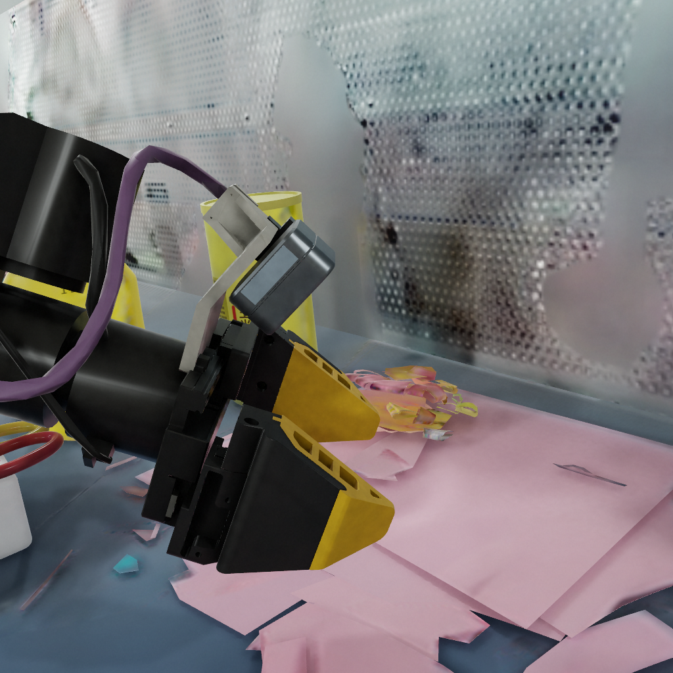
Taking depth into account, the pink paper clipping located at (372,612) and the scissors located at (43,453) are 0.239 metres apart.
The estimated depth of the pink paper clipping located at (372,612) from the camera is 0.373 metres.
The distance between the lens and the spot at pixel (475,268) is 0.680 metres.
Measured from the camera, the spot at pixel (90,69) is 1.215 metres away.
